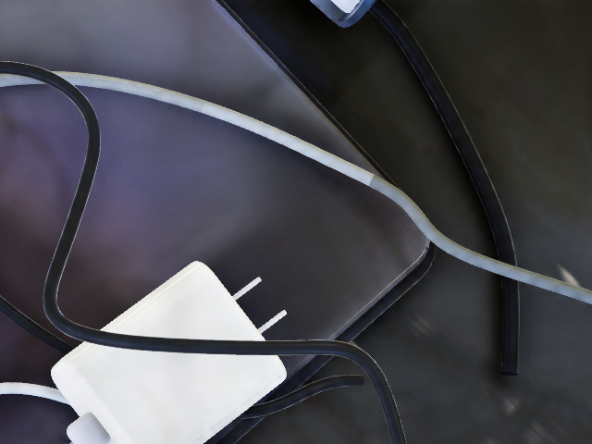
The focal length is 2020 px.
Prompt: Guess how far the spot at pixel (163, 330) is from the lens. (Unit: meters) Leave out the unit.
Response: 0.57

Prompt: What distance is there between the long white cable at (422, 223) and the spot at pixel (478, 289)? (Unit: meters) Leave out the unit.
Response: 0.04

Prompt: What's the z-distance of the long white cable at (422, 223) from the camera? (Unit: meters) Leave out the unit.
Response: 0.61

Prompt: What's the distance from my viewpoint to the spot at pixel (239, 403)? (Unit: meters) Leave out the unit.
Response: 0.57

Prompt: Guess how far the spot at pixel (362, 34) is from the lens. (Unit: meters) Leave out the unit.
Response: 0.65

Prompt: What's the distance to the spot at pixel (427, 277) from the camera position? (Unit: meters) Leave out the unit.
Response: 0.64

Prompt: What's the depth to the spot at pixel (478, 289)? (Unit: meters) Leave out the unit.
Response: 0.64

